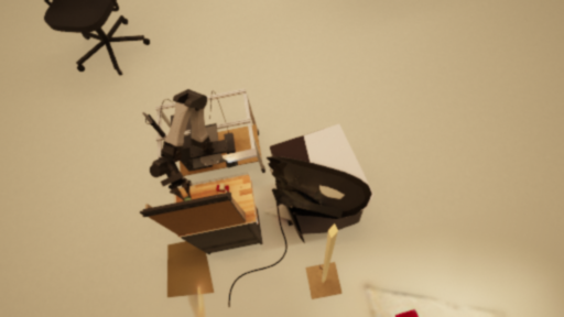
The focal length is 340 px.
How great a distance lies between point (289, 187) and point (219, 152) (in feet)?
1.363

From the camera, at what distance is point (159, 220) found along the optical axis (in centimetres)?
141.6

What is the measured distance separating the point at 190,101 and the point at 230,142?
2.691ft

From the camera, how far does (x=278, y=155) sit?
6.060 feet

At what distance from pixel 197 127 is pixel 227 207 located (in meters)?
0.430

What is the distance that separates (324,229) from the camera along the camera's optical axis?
6.749 ft

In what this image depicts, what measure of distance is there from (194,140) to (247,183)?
1.117 feet

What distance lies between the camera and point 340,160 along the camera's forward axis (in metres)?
1.798

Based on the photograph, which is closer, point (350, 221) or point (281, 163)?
point (281, 163)

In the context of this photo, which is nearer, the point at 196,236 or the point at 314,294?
the point at 196,236

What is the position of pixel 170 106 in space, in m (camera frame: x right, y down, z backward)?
(-0.655, -0.306, -1.983)

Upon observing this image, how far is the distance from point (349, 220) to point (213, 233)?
2.664 feet

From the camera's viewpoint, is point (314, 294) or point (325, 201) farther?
point (314, 294)

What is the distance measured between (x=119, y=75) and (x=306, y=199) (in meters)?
2.071

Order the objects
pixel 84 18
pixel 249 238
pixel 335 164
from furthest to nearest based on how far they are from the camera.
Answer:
pixel 84 18, pixel 249 238, pixel 335 164

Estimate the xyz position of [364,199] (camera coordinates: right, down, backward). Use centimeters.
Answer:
(40.7, 20.5, -168.0)

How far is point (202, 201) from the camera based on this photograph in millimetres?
1299

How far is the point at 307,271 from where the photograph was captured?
79.64 inches

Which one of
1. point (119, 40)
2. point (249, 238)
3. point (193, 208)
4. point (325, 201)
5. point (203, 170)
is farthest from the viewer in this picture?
point (119, 40)

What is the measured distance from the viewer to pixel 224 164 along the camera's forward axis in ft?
7.234

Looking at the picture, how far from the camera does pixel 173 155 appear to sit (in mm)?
1467

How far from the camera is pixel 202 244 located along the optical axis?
1881 mm

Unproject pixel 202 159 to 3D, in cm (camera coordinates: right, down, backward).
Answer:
(-42.4, 0.3, -179.6)
